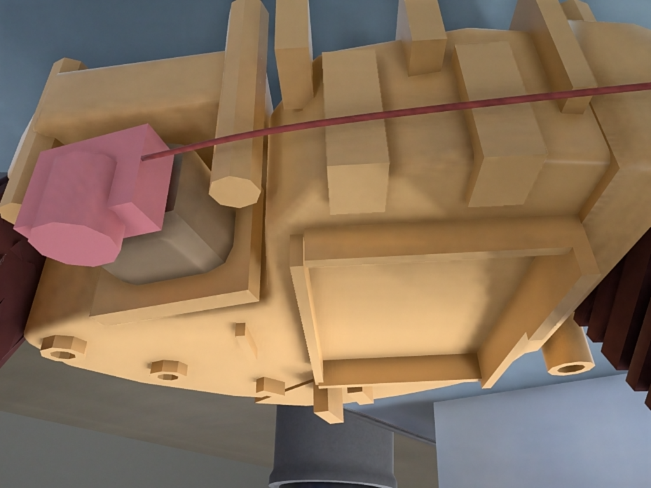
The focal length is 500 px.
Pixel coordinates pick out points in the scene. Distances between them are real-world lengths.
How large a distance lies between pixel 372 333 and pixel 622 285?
1.29 inches

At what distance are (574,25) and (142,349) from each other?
0.07 m

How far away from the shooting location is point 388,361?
0.264 ft

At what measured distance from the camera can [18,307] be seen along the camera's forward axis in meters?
0.07

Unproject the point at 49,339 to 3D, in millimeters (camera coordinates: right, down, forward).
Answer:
(-38, 13, 69)

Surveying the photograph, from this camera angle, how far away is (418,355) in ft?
0.26

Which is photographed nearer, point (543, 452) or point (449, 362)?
point (449, 362)

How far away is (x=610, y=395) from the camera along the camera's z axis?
184 millimetres

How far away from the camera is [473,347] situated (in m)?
0.08

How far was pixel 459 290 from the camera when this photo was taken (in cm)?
6.1

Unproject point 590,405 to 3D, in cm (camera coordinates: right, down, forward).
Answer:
(9.9, 6.0, 18.7)

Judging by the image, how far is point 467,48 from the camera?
1.77 inches

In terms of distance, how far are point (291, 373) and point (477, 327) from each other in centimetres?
3.3

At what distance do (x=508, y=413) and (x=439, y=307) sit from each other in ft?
0.54

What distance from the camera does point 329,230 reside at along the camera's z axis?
1.88 inches

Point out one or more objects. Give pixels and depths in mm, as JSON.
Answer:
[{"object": "tan subassembly", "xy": [474, 265], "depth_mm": 56}]

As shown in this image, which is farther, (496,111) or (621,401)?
(621,401)

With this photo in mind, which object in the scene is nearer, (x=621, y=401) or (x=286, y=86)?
(x=286, y=86)
